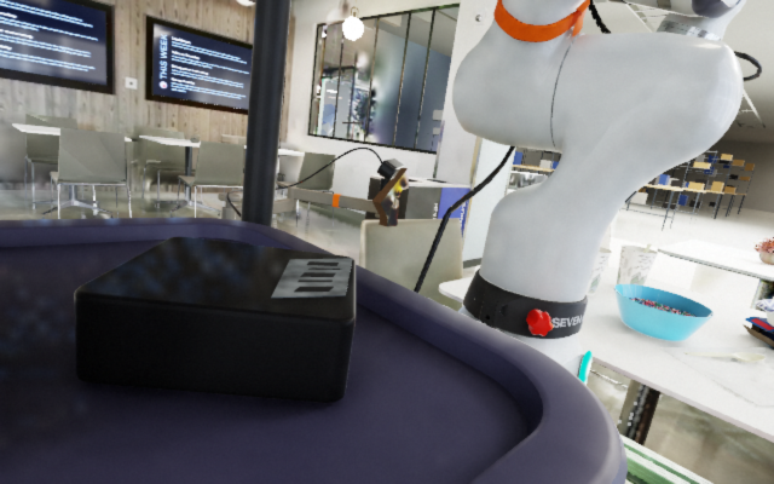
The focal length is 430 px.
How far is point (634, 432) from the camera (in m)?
1.003
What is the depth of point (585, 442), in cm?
15.8
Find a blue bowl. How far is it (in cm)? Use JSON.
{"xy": [643, 313], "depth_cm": 82.0}
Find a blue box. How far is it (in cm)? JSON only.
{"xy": [761, 326], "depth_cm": 89.4}
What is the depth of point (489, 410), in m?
0.193
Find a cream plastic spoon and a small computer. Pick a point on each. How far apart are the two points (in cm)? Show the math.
Cream plastic spoon: at (738, 356), depth ≈ 79.1 cm
Small computer: at (125, 334), depth ≈ 16.4 cm
Offset across the image ≈ 77.6 cm
Depth offset = 79.1 − 16.4 = 62.7 cm
Straight-line distance = √(offset across the image² + depth offset²) = √(77.6² + 62.7²) = 99.8 cm
